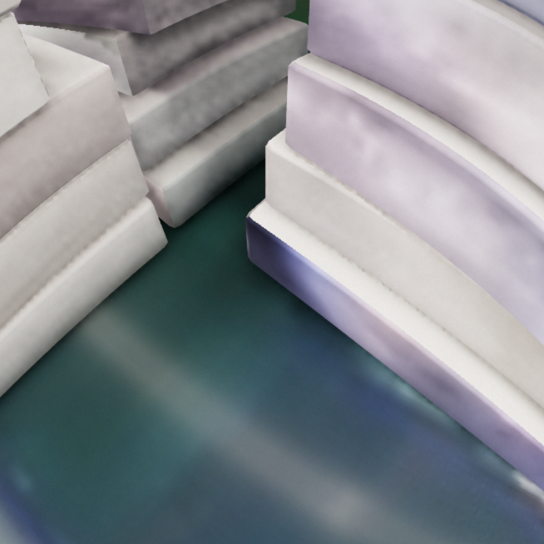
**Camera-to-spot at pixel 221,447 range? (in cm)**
10.0 cm.

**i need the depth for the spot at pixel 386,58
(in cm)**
5.8 cm.

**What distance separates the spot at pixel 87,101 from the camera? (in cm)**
7.3 cm.

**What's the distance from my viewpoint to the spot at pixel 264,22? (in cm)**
13.6 cm.

